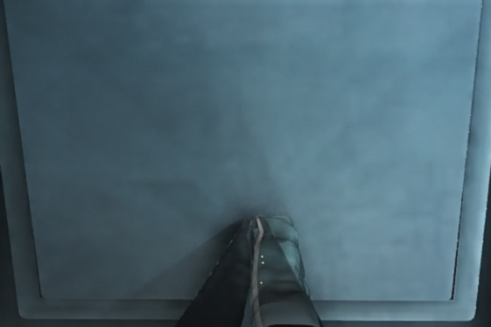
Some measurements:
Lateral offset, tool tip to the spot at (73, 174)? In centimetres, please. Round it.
I'd say 3 centimetres left.
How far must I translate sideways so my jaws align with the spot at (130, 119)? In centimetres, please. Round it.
My estimate is 2 centimetres left.
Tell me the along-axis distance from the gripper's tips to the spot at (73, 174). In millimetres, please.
Something like 6 millimetres.
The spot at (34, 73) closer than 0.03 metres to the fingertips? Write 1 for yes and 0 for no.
0
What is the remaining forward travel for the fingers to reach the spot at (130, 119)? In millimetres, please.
10 millimetres in the pointing direction.
